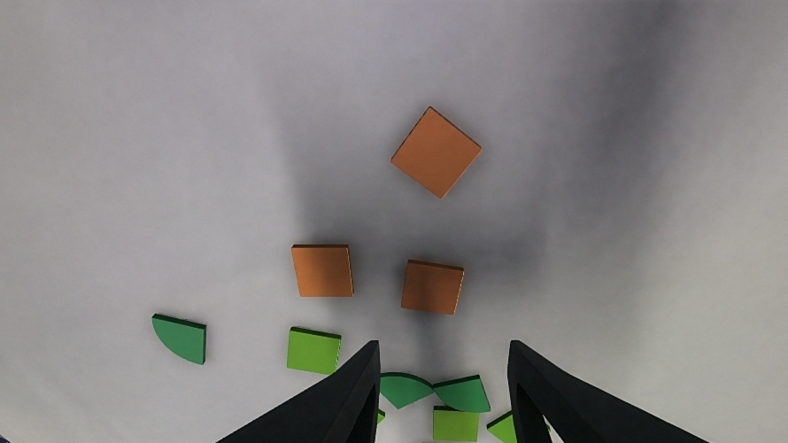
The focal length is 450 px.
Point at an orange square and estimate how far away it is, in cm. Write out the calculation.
Location: (433, 296)
Edge pixels: (404, 283), (459, 291)
Span in the image = sqrt((459 - 404)^2 + (291 - 283)^2) = 56 px
Physical span: about 2.6 cm
Depth = focal length * physical span / span in the image = 450 * 2.6 / 56 = 20.9 cm
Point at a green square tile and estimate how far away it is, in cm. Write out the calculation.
Location: (314, 345)
Edge pixels: (287, 346), (338, 355)
Span in the image = sqrt((338 - 287)^2 + (355 - 346)^2) = 52 px
Physical span: about 2.6 cm
Depth = focal length * physical span / span in the image = 450 * 2.6 / 52 = 22.5 cm
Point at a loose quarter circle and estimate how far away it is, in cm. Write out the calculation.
Location: (467, 393)
Edge pixels: (443, 401), (485, 392)
Span in the image = sqrt((485 - 443)^2 + (401 - 392)^2) = 43 px
Physical span: about 2.3 cm
Depth = focal length * physical span / span in the image = 450 * 2.3 / 43 = 24.1 cm
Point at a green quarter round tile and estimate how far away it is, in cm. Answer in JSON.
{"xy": [184, 343], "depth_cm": 23.3}
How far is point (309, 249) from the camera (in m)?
0.201
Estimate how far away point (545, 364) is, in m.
0.120
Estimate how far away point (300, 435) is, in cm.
8.0
